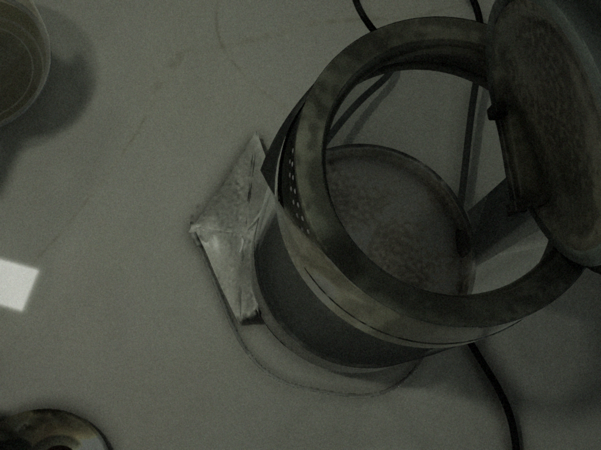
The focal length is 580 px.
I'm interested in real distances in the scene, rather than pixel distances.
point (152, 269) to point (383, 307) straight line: 27.0 centimetres
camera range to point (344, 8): 50.8 centimetres
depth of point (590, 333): 45.6 centimetres
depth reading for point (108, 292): 43.0 centimetres
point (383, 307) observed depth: 20.8 centimetres
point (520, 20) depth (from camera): 19.5 centimetres
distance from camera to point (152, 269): 43.7 centimetres
